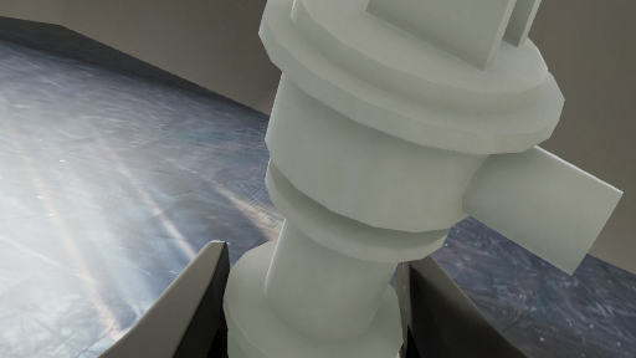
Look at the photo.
### What depth would a depth sensor at the camera report for the point at (478,70) (inches)?
approximately 3.0 inches

### How far apart, point to point, are the point at (544,157) and the point at (345,325) (inches)?
approximately 1.6 inches

### Depth of the point at (495,333) from the viewer (inches)?
approximately 3.3 inches

### Give the depth of the point at (508,233) relative to the camera. I need it in inches.
approximately 3.4 inches

### How far from the camera would you say the point at (365,46) is (inches)?
approximately 3.0 inches

